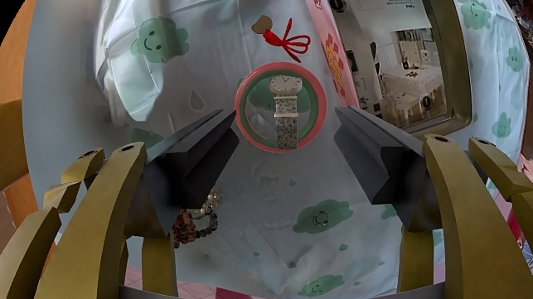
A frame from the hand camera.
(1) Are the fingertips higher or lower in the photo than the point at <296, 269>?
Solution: In the photo, the fingertips appear higher than the point at <296, 269>.
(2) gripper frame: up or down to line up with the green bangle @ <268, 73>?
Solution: For pointing at the green bangle @ <268, 73>, the required vertical shift in the tool frame is up.
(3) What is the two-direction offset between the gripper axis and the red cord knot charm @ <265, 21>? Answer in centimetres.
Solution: To center the red cord knot charm @ <265, 21> on the tool axis, the gripper moves 1.9 centimetres to the left and 7.9 centimetres up.
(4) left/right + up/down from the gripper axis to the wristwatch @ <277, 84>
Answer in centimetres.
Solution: You'd move 0.7 centimetres to the left and 2.0 centimetres up.
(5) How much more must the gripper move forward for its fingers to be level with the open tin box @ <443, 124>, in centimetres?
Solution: 8.4 centimetres along the approach axis.
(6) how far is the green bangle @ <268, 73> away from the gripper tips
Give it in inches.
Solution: Around 2.5 inches, I'd say.
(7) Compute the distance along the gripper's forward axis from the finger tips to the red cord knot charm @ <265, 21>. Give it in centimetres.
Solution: 8.5 centimetres more.
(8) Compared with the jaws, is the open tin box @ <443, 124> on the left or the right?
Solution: The open tin box @ <443, 124>? right.
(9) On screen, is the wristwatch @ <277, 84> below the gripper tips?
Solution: No.
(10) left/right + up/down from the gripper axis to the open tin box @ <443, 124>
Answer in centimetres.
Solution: In the gripper frame, pointing the fingers straight at the open tin box @ <443, 124> calls for a shift of 18.1 centimetres to the right and 1.3 centimetres down.
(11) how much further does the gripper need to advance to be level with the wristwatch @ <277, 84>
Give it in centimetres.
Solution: About 5.5 centimetres along the axis.
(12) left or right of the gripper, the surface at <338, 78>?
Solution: That's right.
